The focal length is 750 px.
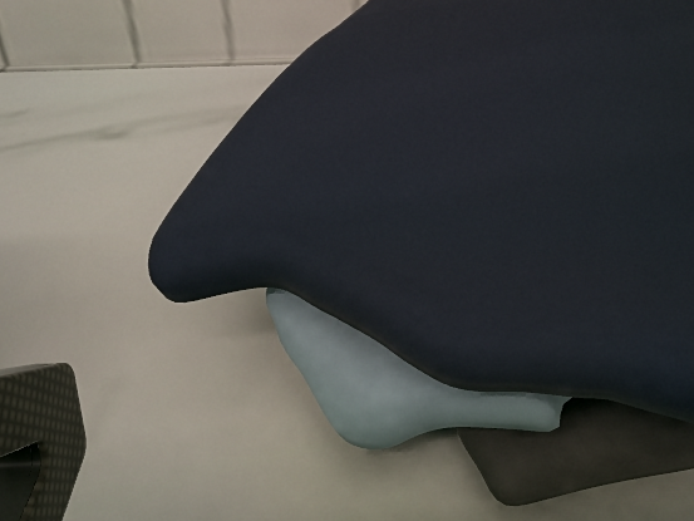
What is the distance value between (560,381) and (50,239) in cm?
22.1

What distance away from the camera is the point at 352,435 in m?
0.182

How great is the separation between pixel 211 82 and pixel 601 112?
0.285m

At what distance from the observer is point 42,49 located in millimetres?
477

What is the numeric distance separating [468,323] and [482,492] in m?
0.065

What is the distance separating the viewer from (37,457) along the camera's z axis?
9.3cm

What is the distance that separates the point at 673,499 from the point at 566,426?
0.038 metres

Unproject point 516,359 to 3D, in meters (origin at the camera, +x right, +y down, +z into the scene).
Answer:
(0.032, 0.019, 0.136)

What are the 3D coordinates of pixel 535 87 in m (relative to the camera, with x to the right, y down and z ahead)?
(0.048, -0.043, 0.193)

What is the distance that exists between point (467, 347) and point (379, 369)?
37 millimetres

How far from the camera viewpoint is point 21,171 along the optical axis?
0.340m

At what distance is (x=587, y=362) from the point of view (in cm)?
13.0

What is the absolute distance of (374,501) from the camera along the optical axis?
0.611ft

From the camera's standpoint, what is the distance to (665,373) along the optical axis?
122mm

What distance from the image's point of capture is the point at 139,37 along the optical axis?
0.475 m

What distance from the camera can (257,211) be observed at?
0.190 meters

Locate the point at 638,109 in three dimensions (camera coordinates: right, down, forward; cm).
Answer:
(6.7, -3.4, 17.2)
